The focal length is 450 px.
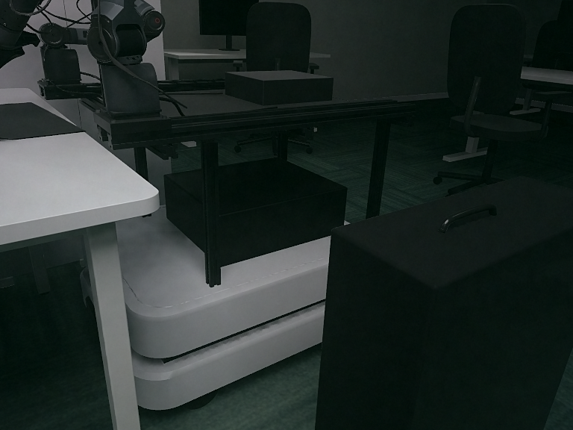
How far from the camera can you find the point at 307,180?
1.482 m

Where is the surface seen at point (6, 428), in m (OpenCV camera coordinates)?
(-0.719, 0.548, 1.153)

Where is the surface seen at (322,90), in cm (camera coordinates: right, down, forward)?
(11.1, -38.1, 137.9)

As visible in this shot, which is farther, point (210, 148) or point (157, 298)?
point (157, 298)

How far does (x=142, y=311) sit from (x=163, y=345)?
9.6cm

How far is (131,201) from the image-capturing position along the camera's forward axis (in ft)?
2.028

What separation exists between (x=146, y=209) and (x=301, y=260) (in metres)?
0.727

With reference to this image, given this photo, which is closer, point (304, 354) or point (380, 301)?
point (380, 301)

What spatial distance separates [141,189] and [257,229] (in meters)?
0.636

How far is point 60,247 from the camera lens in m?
1.835

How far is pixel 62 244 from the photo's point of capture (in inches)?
72.25

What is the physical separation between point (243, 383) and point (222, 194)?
22.11 inches

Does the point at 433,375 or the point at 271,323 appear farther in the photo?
the point at 271,323

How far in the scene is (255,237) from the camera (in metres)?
1.285

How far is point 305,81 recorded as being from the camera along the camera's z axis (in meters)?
1.331

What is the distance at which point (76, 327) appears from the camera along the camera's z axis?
1.539 m

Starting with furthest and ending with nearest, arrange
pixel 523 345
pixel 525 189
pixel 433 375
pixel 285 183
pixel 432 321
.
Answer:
pixel 285 183, pixel 525 189, pixel 523 345, pixel 433 375, pixel 432 321

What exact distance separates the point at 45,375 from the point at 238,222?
2.444 ft

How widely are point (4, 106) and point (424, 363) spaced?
1.212 metres

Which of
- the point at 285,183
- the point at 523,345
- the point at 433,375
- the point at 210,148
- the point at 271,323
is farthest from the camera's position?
the point at 285,183

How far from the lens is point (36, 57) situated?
5.132ft

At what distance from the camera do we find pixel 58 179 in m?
0.688

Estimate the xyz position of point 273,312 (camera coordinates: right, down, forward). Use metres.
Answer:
(-0.036, 0.268, 1.237)
